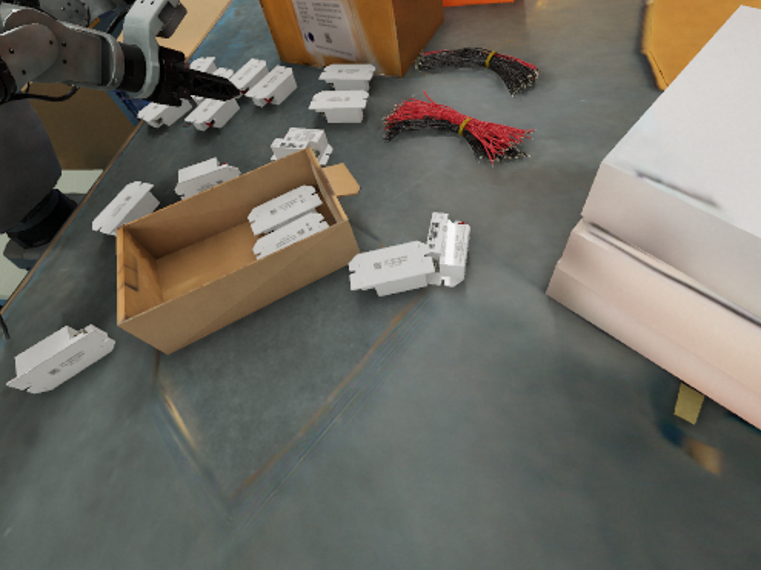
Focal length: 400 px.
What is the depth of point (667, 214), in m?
0.240
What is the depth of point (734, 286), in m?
0.236
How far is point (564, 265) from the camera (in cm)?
32.1
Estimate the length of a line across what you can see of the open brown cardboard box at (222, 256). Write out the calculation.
Real size: about 22.8 cm
Opposite edges: (117, 302), (341, 206)
Apparent size = sqrt((341 - 117)^2 + (302 - 206)^2) = 244 px
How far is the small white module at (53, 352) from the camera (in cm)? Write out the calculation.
Real size: about 4.7 cm
Opposite edges: (45, 338), (69, 377)
Apparent size = sqrt((69 - 45)^2 + (377 - 338)^2) = 46 px
Distance from the camera = focal length * real size / apparent size = 400 * 4.7 / 46 = 40.9 cm
